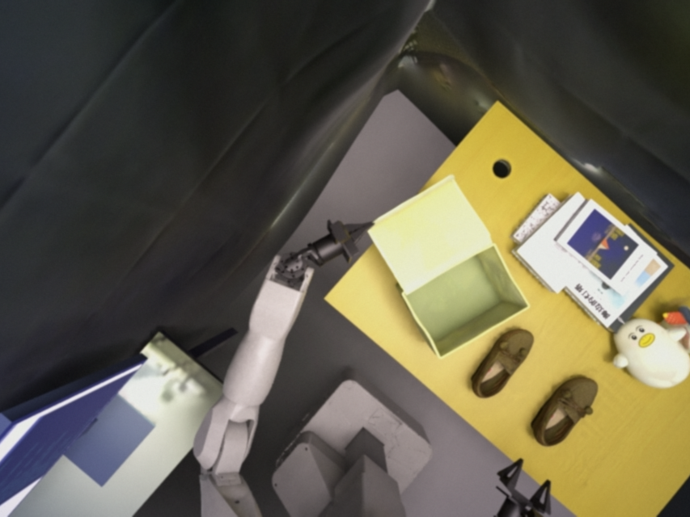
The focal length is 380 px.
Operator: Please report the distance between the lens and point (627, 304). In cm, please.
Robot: 102.2
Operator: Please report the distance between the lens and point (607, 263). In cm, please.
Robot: 99.8
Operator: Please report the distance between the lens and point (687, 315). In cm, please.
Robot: 97.4
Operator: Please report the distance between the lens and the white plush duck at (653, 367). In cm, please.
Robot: 98.9
